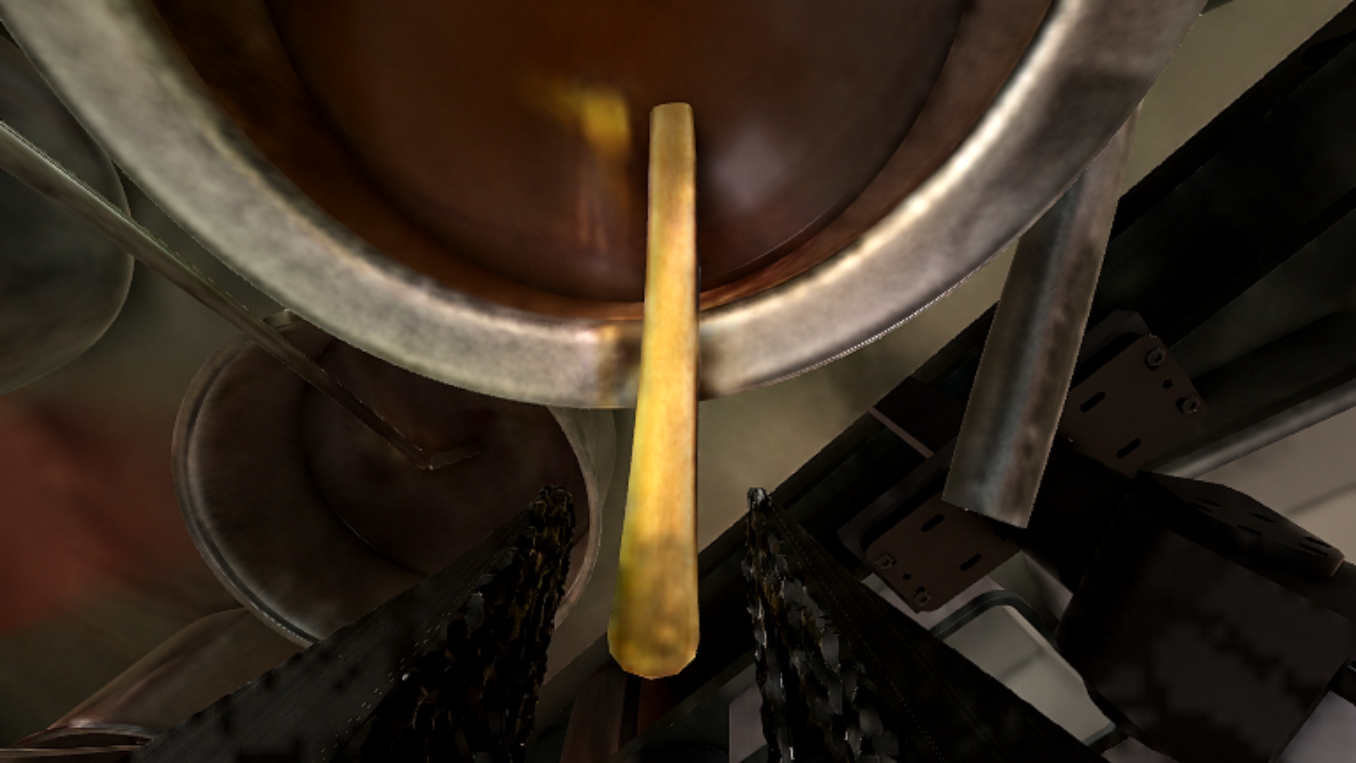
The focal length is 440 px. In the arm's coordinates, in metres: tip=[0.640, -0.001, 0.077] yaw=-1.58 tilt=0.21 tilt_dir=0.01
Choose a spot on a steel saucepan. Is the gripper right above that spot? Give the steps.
Steel saucepan: at (1056, 294)
Spot straight below the gripper: (658, 502)
Offset right in the picture ~ 0.133 m
Offset up in the picture ~ 0.049 m
Picture right, in the arm's axes = (cos(yaw), sin(yaw)) = (cos(-1.58), sin(-1.58)) = (-0.009, -1.000)
Picture up, in the arm's axes = (-sin(yaw), cos(yaw)) = (1.000, -0.009)
Move = offset right * picture right + offset up * picture up = 0.133 * (-0.009, -1.000) + 0.049 * (1.000, -0.009) = (0.048, -0.133) m
New position = tip + move = (0.640, -0.001) + (0.048, -0.133) = (0.688, -0.134) m
Length of the move = sqrt(0.048**2 + (-0.133)**2) = 0.141 m
Lined up (within 0.02 m)? 0.141 >= 0.02, so no
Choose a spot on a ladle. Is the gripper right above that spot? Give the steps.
Ladle: at (55, 182)
Spot straight below the gripper: (658, 502)
Offset right in the picture ~ -0.184 m
Offset up in the picture ~ 0.070 m
Picture right, in the arm's axes = (cos(yaw), sin(yaw)) = (cos(-1.58), sin(-1.58)) = (-0.009, -1.000)
Picture up, in the arm's axes = (-sin(yaw), cos(yaw)) = (1.000, -0.009)
Move = offset right * picture right + offset up * picture up = -0.184 * (-0.009, -1.000) + 0.070 * (1.000, -0.009) = (0.072, 0.183) m
New position = tip + move = (0.640, -0.001) + (0.072, 0.183) = (0.712, 0.182) m
Length of the move = sqrt(0.072**2 + 0.183**2) = 0.197 m
Lined up (within 0.02 m)? 0.197 >= 0.02, so no
